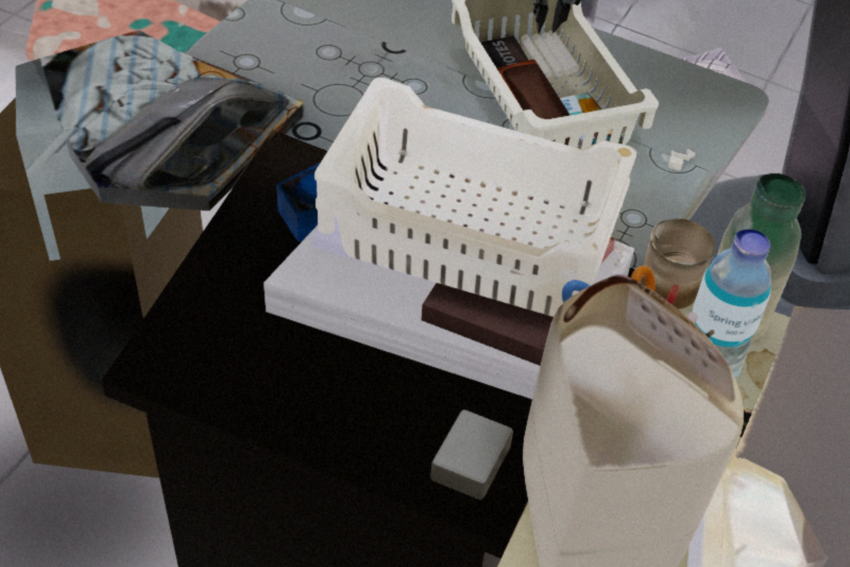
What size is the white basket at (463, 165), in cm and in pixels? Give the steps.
Physical size ≈ 30.1 cm
Edges: (334, 141), (613, 219)
Size in the image = √((613 − 334)² + (219 − 141)²) = 290 px
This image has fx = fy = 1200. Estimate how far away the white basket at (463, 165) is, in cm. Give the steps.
Depth = focal length × physical size ÷ size in the image = 1200 × 30.1 ÷ 290 = 124.6 cm
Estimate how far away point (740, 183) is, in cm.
233.1
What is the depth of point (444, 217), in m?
1.32
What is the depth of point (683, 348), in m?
1.10
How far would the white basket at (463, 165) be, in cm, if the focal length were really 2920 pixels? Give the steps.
Depth = focal length × physical size ÷ size in the image = 2920 × 30.1 ÷ 290 = 303.1 cm
